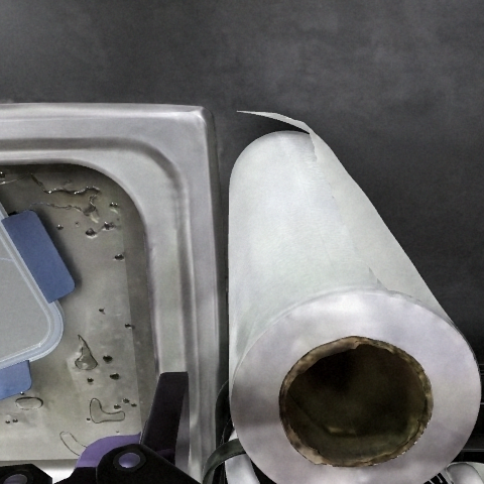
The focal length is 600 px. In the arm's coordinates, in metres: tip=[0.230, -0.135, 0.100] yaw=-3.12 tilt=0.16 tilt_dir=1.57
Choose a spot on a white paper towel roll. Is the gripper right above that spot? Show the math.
White paper towel roll: pixel (351, 357)
Spot straight below the gripper: (281, 185)
Error right in the picture ≈ 0.010 m
Error up in the picture ≈ -0.015 m
Picture right, in the arm's axes = (cos(yaw), sin(yaw)) = (cos(-3.12), sin(-3.12)) = (-1.000, -0.022)
Picture up, in the arm's axes = (-sin(yaw), cos(yaw)) = (0.022, -1.000)
Move = error right · picture right + error up · picture up = 0.010 · (-1.000, -0.022) + (-0.015) · (0.022, -1.000) = (-0.010, 0.015) m
Goal = tip + move = (0.230, -0.135) + (-0.010, 0.015) = (0.220, -0.120) m
Distance to move = √((-0.010)² + 0.015²) = 0.018 m
Lined up (within 0.02 m)? 0.018 < 0.02, so yes
